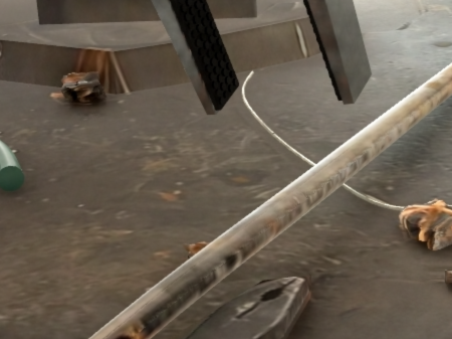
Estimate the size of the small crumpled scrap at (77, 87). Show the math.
Actual size ≈ 2.4 cm
Edge pixels: (61, 88), (102, 86)
Size in the image = √((102 − 61)² + (88 − 86)²) = 41 px
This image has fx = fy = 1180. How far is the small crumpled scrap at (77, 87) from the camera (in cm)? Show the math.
Distance = focal length × actual size / size in the image = 1180 × 2.4 / 41 = 69.1 cm
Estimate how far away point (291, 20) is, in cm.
72.1
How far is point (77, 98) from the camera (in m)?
0.68
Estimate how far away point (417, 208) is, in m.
0.51
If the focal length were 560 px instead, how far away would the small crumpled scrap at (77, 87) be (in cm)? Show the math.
Distance = focal length × actual size / size in the image = 560 × 2.4 / 41 = 32.8 cm
